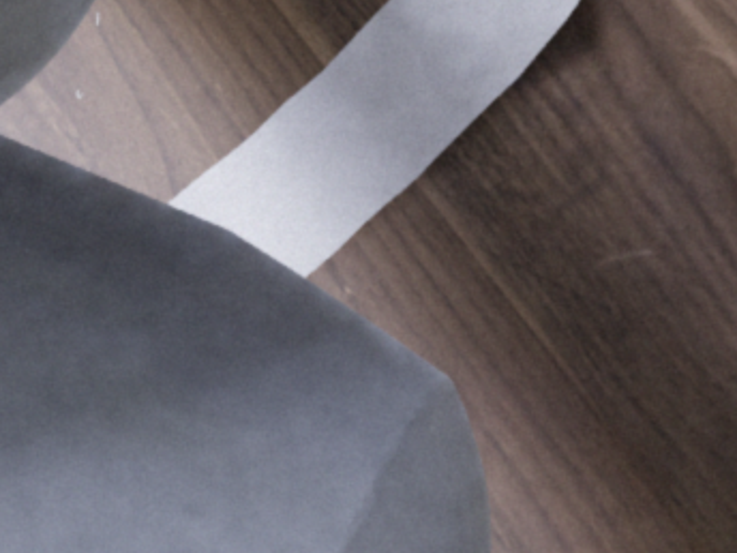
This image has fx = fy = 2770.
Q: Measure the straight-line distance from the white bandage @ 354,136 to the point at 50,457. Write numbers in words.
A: four hundred seventy-two millimetres
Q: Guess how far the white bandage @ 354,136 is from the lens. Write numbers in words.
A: eight hundred eighty-three millimetres
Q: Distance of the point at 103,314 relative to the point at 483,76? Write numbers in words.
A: four hundred seventy-one millimetres
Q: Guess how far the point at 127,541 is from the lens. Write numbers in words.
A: four hundred eighteen millimetres
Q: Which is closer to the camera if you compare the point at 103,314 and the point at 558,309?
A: the point at 103,314
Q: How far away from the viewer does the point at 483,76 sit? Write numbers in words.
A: eight hundred ninety millimetres
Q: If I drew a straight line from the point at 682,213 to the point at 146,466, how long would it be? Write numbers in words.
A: four hundred seventy-six millimetres
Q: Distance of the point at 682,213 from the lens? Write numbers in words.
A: eight hundred seventy-four millimetres
